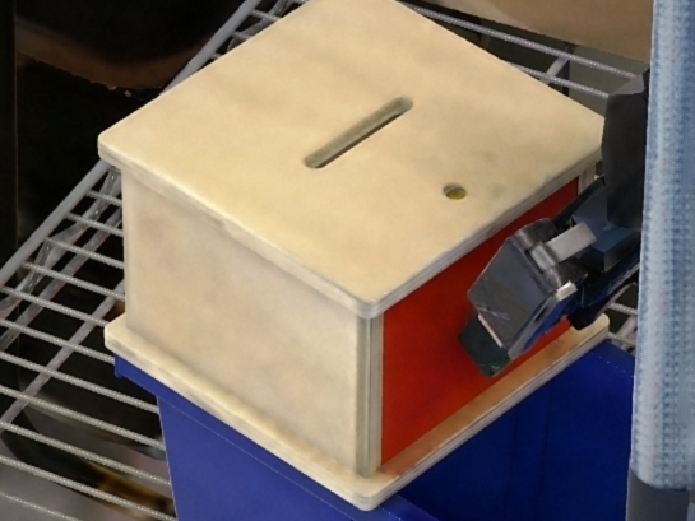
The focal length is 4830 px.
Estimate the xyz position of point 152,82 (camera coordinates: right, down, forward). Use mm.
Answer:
(-116, -106, 2875)

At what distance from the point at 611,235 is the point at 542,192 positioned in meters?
0.102

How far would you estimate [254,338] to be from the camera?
1917 millimetres

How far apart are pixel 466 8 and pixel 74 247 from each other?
0.838 feet

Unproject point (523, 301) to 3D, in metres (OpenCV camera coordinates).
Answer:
(0.066, 0.015, 1.804)

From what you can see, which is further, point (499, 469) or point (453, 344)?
point (499, 469)

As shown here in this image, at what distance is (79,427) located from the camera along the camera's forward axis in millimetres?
3056

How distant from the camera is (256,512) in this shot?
6.544 ft

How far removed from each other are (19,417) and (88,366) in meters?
0.068

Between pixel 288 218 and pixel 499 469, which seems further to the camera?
pixel 499 469

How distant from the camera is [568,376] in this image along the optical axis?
6.582 ft

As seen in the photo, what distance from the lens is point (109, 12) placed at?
2.844 m

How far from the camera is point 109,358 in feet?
7.175

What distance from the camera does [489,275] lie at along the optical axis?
181.6 centimetres

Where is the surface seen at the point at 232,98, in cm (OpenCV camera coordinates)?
(-4.6, -6.5, 193.4)

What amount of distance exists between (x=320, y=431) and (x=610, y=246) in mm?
175

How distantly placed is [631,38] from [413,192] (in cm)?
48.3

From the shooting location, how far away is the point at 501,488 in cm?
206.4

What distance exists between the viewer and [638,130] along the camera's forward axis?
177.9cm

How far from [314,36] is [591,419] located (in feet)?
0.653
